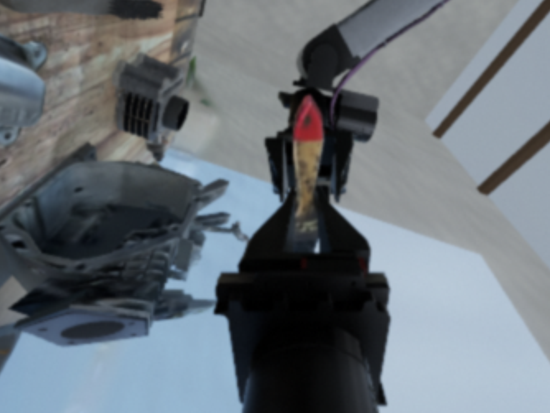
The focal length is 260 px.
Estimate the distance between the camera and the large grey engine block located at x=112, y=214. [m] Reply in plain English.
Looking through the camera, the large grey engine block located at x=112, y=214 is about 0.446 m away.

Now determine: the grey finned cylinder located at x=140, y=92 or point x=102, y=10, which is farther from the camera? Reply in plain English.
In terms of distance to the camera, between the grey finned cylinder located at x=140, y=92 and point x=102, y=10 the larger belongs to the grey finned cylinder located at x=140, y=92.

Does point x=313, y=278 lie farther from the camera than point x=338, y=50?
No

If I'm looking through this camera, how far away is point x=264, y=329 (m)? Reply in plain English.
From the viewpoint of this photo, point x=264, y=329 is 0.133 m away.

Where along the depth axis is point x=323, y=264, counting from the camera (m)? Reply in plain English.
The camera sees point x=323, y=264 at a depth of 0.130 m.

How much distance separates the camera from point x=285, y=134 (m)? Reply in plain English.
Point x=285, y=134 is at a depth of 0.299 m.

